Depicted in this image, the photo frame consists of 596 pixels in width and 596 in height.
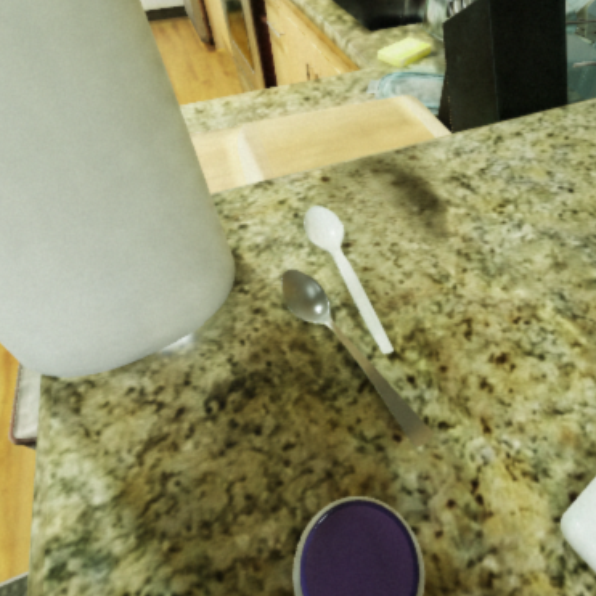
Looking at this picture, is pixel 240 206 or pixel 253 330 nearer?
pixel 253 330

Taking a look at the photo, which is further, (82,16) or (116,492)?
(116,492)

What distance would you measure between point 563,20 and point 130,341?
666 mm

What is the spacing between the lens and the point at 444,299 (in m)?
0.306

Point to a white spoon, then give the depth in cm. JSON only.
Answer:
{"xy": [330, 235], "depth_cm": 36.7}

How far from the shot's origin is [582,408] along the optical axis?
234 millimetres

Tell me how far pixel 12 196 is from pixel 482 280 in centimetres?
31.7

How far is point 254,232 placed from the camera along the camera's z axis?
38.5 centimetres

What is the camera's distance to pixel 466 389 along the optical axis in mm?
256

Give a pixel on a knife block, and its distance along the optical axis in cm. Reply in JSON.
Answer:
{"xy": [500, 61], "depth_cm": 48.1}

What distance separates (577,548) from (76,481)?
29.9cm

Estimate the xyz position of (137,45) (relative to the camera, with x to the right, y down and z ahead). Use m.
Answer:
(-0.072, -0.122, 0.200)

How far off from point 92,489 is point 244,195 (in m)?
0.293

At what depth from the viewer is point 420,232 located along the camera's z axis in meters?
0.358

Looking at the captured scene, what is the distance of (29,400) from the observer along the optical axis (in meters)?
0.667

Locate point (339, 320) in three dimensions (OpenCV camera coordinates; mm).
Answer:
(41, 18, 308)

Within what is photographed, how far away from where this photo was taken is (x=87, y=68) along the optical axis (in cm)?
18.2

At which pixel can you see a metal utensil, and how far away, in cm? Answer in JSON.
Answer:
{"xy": [307, 299], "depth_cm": 32.0}

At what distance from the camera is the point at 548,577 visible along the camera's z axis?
0.608 feet

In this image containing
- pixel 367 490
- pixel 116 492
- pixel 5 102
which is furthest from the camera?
pixel 116 492
